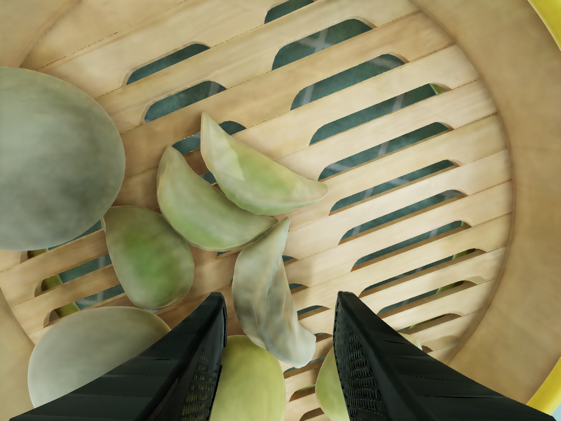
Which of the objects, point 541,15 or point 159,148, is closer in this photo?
point 541,15

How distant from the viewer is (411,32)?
102 millimetres

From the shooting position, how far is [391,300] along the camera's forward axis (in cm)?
13.4

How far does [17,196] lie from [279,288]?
7.8cm

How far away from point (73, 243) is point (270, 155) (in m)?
0.084

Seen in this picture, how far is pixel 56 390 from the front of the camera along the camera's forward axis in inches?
3.47

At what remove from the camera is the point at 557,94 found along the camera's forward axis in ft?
0.282

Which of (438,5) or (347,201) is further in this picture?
(347,201)

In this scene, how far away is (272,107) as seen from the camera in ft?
0.353

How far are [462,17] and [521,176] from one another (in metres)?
0.062

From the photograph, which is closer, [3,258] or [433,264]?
[3,258]

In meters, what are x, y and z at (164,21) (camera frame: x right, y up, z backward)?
(-0.038, 0.061, -0.099)

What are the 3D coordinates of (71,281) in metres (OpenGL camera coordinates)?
(-0.085, -0.029, -0.124)

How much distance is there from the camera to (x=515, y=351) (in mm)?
118

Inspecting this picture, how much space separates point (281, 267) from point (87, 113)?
0.251 feet

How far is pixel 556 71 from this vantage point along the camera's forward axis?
0.269ft

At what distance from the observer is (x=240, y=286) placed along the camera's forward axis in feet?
0.358
